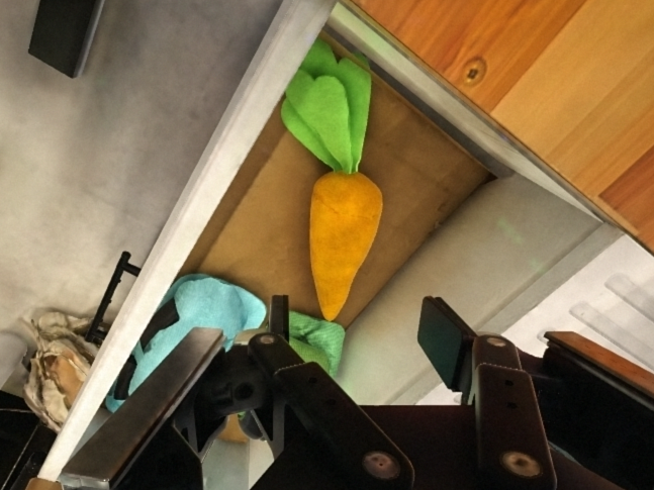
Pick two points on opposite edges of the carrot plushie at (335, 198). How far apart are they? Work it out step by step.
Physical span ≈ 14.8 cm
Opposite edges: (320, 39), (345, 301)
Span in the image = √((345 - 320)² + (301 - 39)²) = 263 px
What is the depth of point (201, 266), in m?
0.26
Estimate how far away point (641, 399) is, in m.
0.09
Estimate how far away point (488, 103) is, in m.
0.14
